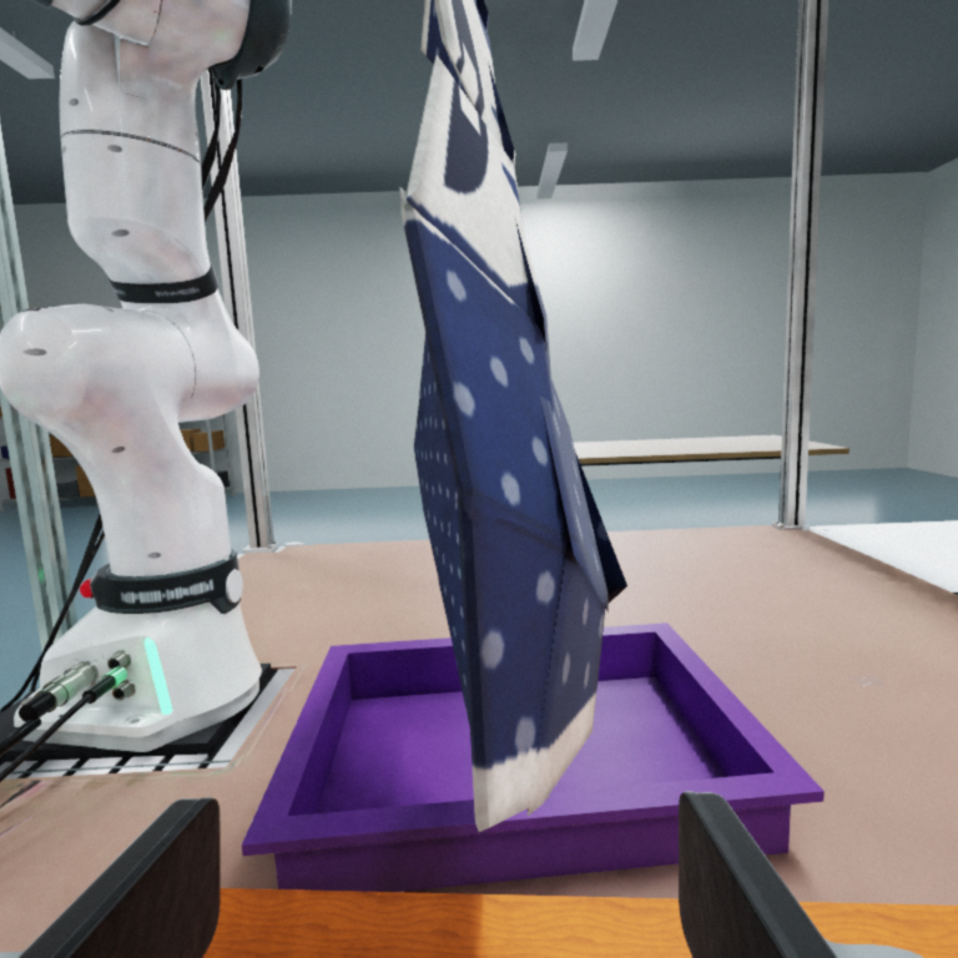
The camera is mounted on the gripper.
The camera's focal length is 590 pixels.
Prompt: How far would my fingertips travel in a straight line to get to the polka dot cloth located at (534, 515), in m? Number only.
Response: 0.076

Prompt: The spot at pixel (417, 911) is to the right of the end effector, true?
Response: Nope

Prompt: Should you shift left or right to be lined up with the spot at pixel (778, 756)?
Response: right

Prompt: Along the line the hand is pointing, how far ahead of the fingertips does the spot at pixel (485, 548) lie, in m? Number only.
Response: 0.037

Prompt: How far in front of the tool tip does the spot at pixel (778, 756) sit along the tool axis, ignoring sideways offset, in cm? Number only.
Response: 33.0

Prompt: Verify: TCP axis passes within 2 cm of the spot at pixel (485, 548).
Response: Nope

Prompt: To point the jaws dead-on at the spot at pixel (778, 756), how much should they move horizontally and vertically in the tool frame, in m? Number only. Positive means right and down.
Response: [0.212, 0.143]

